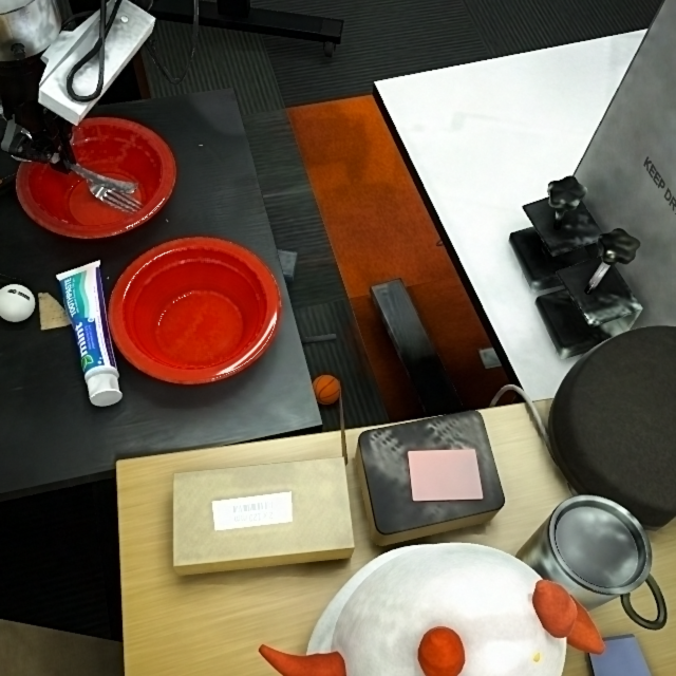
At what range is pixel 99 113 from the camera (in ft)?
3.188

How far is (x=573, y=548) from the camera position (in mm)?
592

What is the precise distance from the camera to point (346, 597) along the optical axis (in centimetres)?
62.6

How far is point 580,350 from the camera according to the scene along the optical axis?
92.8cm

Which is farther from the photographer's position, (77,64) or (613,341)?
(613,341)

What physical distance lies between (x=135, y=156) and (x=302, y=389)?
35.8 cm

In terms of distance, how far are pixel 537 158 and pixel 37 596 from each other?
45.09 inches

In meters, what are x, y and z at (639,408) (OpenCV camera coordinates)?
(0.286, 0.067, 0.718)

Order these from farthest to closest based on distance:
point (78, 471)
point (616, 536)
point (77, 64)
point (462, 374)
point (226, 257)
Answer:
point (462, 374) → point (226, 257) → point (78, 471) → point (77, 64) → point (616, 536)

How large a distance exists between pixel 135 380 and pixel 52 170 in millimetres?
286

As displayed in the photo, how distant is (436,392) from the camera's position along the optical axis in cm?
157.6

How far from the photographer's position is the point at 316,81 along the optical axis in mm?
2058

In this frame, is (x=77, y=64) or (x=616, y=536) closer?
(x=616, y=536)

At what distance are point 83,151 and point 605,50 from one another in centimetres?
83.4

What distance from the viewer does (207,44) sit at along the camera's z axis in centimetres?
210.7

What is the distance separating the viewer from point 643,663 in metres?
0.659

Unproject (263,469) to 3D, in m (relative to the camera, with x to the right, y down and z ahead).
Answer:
(-0.068, 0.119, 0.685)
